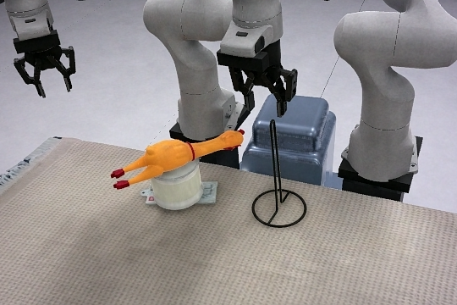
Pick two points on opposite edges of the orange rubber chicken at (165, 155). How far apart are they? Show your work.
Actual size ≈ 33.2 cm
Opposite edges: (110, 175), (242, 129)
Size in pixels = sqrt((242 - 110)^2 + (175 - 129)^2) = 140 px
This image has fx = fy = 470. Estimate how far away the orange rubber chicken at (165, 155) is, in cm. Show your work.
Distance = focal length * actual size / size in pixels = 470 * 33.2 / 140 = 111.5 cm
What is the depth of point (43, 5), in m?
0.999
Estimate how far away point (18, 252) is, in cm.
108.3
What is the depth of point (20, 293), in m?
0.990
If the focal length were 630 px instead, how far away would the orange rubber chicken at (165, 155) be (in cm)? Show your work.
Distance = focal length * actual size / size in pixels = 630 * 33.2 / 140 = 149.4 cm
